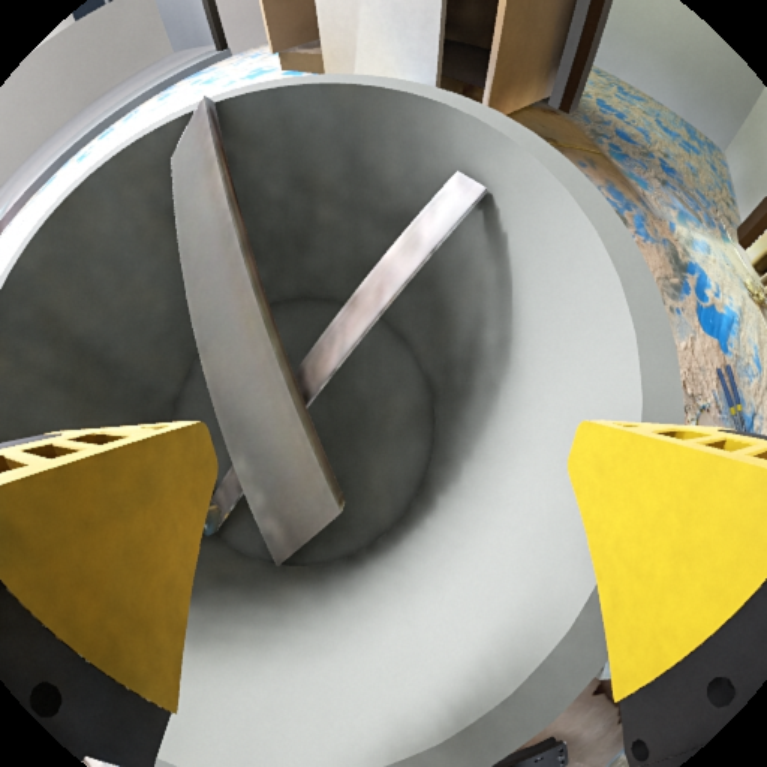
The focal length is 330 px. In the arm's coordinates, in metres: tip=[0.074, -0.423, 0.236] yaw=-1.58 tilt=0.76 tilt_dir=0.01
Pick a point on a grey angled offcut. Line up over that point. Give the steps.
Grey angled offcut: pixel (261, 384)
Spot straight below the gripper: (391, 485)
Offset right in the image ≈ -0.095 m
Offset up in the image ≈ 0.065 m
Image right, in the arm's axes = (cos(yaw), sin(yaw)) = (cos(-1.58), sin(-1.58)) = (-0.009, -1.000)
Image up, in the arm's axes = (-sin(yaw), cos(yaw)) = (1.000, -0.009)
Move = offset right * image right + offset up * image up = -0.095 * (-0.009, -1.000) + 0.065 * (1.000, -0.009) = (0.066, 0.094) m
Target = tip + move = (0.074, -0.423) + (0.066, 0.094) = (0.140, -0.329) m
Distance to move = sqrt(0.066^2 + 0.094^2) = 0.115 m
Lined up before the move (within 0.02 m)? 0.115 >= 0.02, so no
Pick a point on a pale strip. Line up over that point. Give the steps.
Pale strip: pixel (412, 246)
Spot straight below the gripper: (391, 485)
Offset right in the image ≈ 0.015 m
Offset up in the image ≈ 0.144 m
Image right, in the arm's axes = (cos(yaw), sin(yaw)) = (cos(-1.58), sin(-1.58)) = (-0.009, -1.000)
Image up, in the arm's axes = (-sin(yaw), cos(yaw)) = (1.000, -0.009)
Move = offset right * image right + offset up * image up = 0.015 * (-0.009, -1.000) + 0.144 * (1.000, -0.009) = (0.144, -0.016) m
Target = tip + move = (0.074, -0.423) + (0.144, -0.016) = (0.218, -0.439) m
Distance to move = sqrt(0.144^2 + (-0.016)^2) = 0.145 m
Lined up before the move (within 0.02 m)? 0.145 >= 0.02, so no
